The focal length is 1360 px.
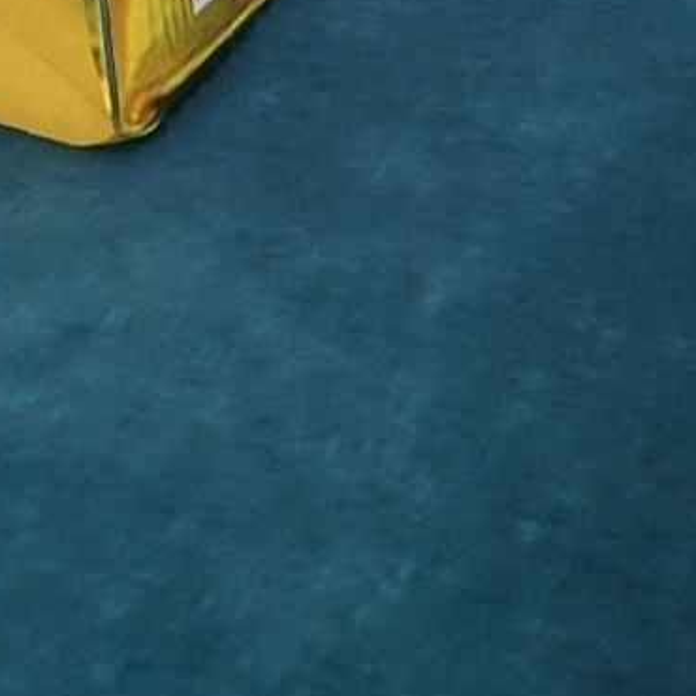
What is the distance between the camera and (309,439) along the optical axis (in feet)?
0.953

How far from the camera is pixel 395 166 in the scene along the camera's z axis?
0.357m

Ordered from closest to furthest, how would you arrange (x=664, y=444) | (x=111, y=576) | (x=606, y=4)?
(x=111, y=576) < (x=664, y=444) < (x=606, y=4)

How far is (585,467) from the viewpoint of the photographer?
284 mm

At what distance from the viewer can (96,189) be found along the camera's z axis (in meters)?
0.353

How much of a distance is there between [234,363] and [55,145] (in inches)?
3.93

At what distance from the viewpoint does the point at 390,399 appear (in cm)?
29.8

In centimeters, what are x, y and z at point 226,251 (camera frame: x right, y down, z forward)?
(-3.0, -2.4, 33.4)

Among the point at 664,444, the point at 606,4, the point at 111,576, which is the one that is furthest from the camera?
the point at 606,4

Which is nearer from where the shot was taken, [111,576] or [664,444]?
[111,576]

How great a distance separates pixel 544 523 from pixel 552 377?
0.133ft

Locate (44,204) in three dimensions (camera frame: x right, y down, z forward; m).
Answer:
(-0.079, -0.037, 0.349)

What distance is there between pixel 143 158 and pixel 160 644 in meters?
0.152

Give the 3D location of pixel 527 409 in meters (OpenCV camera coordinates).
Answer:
(0.038, 0.013, 0.296)

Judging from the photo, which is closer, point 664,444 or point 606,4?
point 664,444

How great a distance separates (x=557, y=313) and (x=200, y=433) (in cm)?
8.8

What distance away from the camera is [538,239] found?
1.100 feet

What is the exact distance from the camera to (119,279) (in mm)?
327

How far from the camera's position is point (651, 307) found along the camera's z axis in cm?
31.8

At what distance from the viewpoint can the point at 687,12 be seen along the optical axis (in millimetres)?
407

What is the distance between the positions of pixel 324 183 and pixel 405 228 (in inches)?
1.08

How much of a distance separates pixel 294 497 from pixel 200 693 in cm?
4.8
